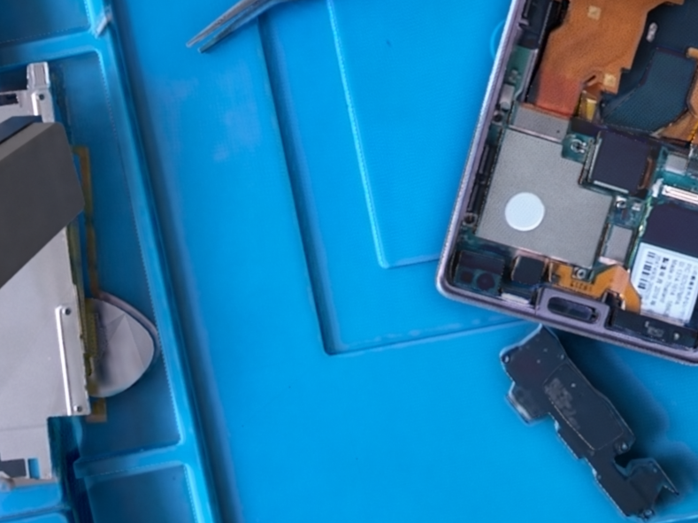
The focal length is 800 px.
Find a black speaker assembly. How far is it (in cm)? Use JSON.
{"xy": [530, 362], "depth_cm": 20.2}
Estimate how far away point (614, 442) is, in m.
0.201
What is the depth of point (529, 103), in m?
0.195
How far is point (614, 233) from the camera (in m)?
0.195
